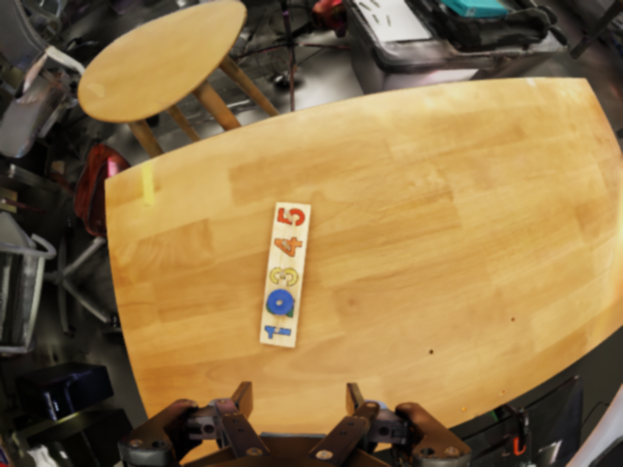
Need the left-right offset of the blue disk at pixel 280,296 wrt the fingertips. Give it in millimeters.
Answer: Laterally, the blue disk at pixel 280,296 lies away from the gripper tips by 36 millimeters to the left.
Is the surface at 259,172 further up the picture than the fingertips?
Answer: Yes.
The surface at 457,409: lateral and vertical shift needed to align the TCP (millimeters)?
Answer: The horizontal and vertical correction to target the surface at 457,409 is 250 millimeters to the right and 153 millimeters down.
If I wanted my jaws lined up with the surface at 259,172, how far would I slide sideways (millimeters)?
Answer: I need to move sideways to line up with the surface at 259,172, and the move is 77 millimeters to the left.
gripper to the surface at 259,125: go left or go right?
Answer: To bring the tool in line with the surface at 259,125, nudge it left.
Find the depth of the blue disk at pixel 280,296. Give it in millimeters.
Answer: The estimated depth of the blue disk at pixel 280,296 from the camera is 414 millimeters.
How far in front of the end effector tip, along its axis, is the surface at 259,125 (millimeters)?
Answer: The along-axis distance from the fingertips to the surface at 259,125 works out to 258 millimeters.
